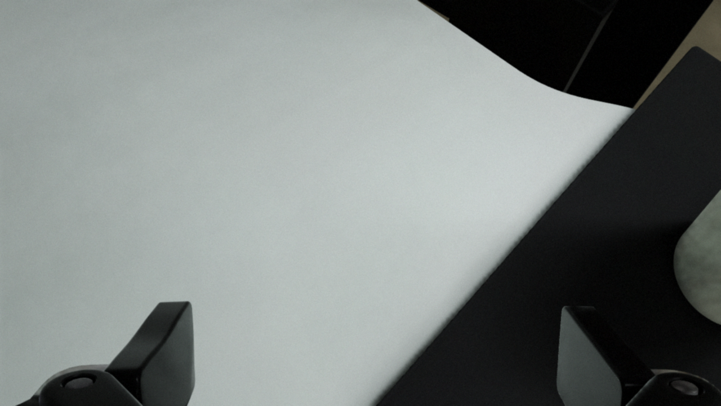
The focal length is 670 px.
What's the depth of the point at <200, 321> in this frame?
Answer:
13.7 inches.
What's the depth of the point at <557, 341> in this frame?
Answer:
13.2 inches.
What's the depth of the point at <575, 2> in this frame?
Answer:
33.6 inches.
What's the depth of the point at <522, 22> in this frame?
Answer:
37.3 inches.
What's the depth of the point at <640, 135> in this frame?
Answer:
15.0 inches.
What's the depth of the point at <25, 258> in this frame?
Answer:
14.1 inches.
